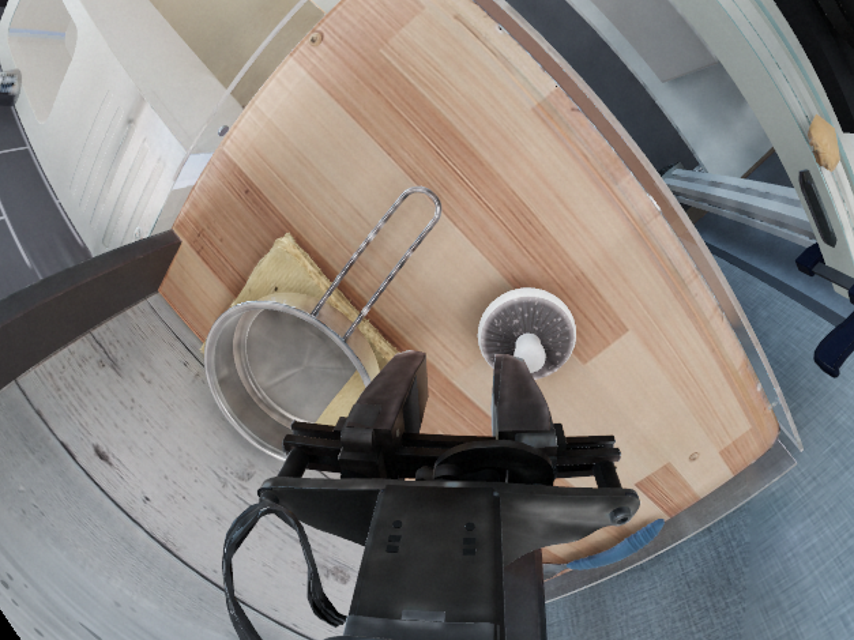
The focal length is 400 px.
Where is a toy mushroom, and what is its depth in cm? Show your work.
Position in the image: (550, 345)
Edge pixels: (480, 319), (574, 344)
Size in the image = sqrt((574 - 480)**2 + (344 - 319)**2) = 97 px
Real size ~ 4.5 cm
Distance = focal length * real size / size in the image = 400 * 4.5 / 97 = 18.6 cm
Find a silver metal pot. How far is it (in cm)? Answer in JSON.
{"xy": [293, 377], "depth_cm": 20.3}
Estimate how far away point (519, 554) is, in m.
0.09
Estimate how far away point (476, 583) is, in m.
0.06
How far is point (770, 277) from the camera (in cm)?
41.3
